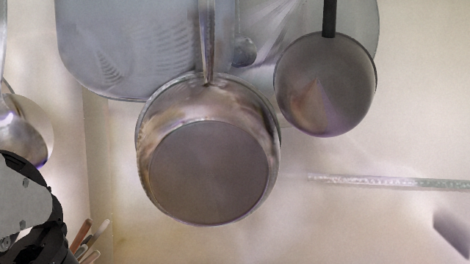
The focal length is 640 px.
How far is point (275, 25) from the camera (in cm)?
77.4
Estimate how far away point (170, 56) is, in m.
0.696
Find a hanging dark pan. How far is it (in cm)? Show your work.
Pixel: (316, 105)
Endpoints: (290, 124), (358, 41)
Apparent size = sqrt((358 - 290)**2 + (124 - 41)**2) = 107 px
Actual size ~ 11.8 cm
Distance = focal length * actual size / apparent size = 640 * 11.8 / 107 = 70.6 cm
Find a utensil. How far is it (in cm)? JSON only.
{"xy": [89, 260], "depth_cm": 80.4}
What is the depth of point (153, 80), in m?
0.705
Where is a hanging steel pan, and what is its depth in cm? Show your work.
Pixel: (209, 170)
Endpoints: (156, 90), (280, 155)
Apparent size = sqrt((280 - 156)**2 + (155 - 90)**2) = 140 px
Actual size ~ 15.5 cm
Distance = focal length * actual size / apparent size = 640 * 15.5 / 140 = 70.9 cm
